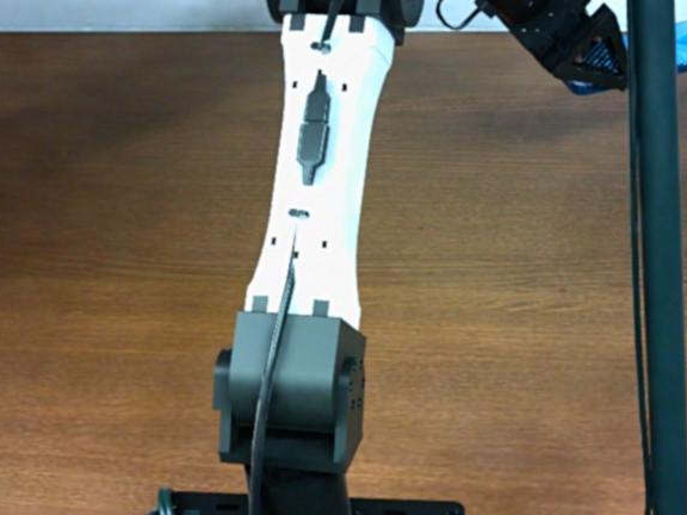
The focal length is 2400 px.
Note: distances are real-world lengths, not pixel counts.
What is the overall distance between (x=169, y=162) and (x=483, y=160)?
0.269 meters

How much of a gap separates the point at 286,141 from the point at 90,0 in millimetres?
796

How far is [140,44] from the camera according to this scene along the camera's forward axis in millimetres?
2238

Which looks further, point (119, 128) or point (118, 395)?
point (119, 128)

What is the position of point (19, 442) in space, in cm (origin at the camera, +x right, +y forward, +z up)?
(-23.1, 172.0, -13.2)

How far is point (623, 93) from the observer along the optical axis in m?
2.057

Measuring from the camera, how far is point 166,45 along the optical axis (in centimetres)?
223.0

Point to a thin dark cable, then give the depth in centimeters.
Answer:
(639, 365), 139.9 centimeters

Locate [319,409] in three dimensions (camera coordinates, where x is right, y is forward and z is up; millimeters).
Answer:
(-15, 1458, -92)

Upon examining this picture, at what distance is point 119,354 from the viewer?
5.911 ft

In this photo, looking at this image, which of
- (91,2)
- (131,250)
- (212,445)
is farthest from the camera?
(91,2)

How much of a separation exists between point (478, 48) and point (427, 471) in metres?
0.621

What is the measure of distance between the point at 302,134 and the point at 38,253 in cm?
50.8

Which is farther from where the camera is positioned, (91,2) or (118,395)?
(91,2)

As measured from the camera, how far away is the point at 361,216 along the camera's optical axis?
1.933 m

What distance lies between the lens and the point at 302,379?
4.780 feet

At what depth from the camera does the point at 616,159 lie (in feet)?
6.447

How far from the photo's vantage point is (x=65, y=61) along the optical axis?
222.5 cm
